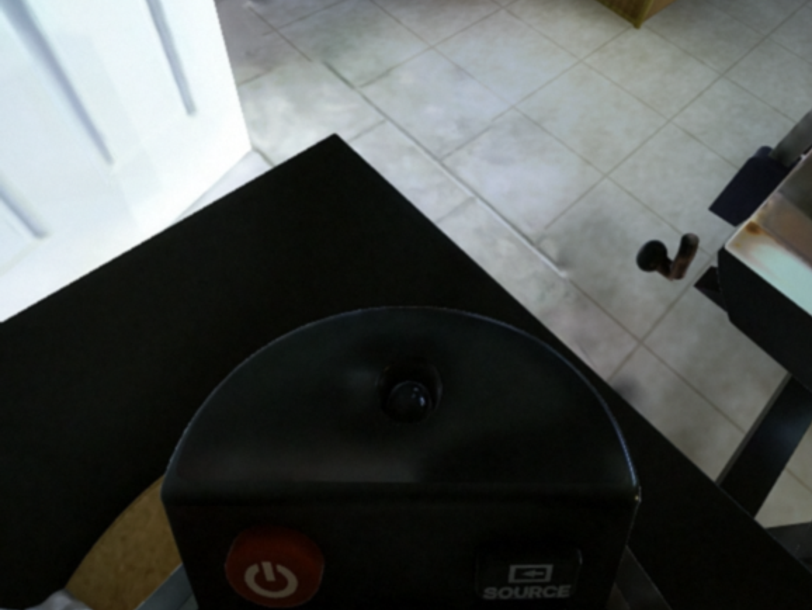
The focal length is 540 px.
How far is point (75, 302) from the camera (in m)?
0.25
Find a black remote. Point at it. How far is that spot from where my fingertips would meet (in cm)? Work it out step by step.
Where the fingertips would meet: at (413, 606), depth ≈ 7.7 cm
Black remote: at (365, 457), depth ≈ 5.0 cm
Ahead = object depth - fingertip depth = 5.0 - 7.7 = -2.7 cm
Right of the fingertips ≈ -0.2 cm
Down from the fingertips ≈ -3.2 cm
Total distance = √(ahead² + right² + down²) = √((-2.7)² + (-0.2)² + (-3.2)²) = 4.2 cm
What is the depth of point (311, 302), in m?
0.26
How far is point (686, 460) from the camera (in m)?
0.24
